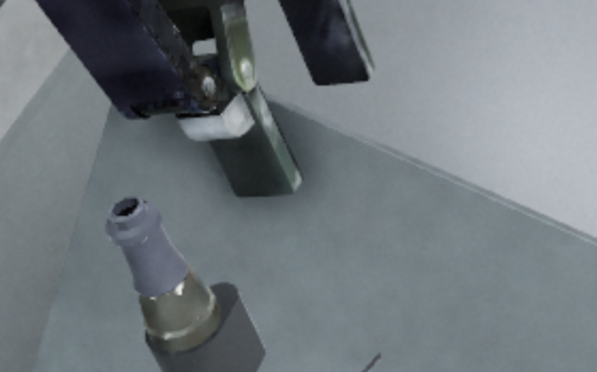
Please report the distance between the lens and the surface at (527, 118).
(A) 358 millimetres
(B) 733 millimetres
(C) 174 millimetres
(D) 1503 millimetres

B

Find the depth of the surface at (206, 148).
(A) 89 millimetres
(B) 192 millimetres
(C) 410 millimetres
(D) 42 millimetres

C

How far into the scene is the surface at (593, 214), counting from the camera?
(A) 1282 millimetres
(B) 2308 millimetres
(C) 4156 millimetres
(D) 712 millimetres

D

I want to know how far the surface at (176, 338) is from the surface at (84, 296).
(A) 193 millimetres
(B) 120 millimetres

A

What depth does the camera see the surface at (176, 338) at?
(A) 138 millimetres
(B) 860 millimetres
(C) 254 millimetres
(D) 467 millimetres

C

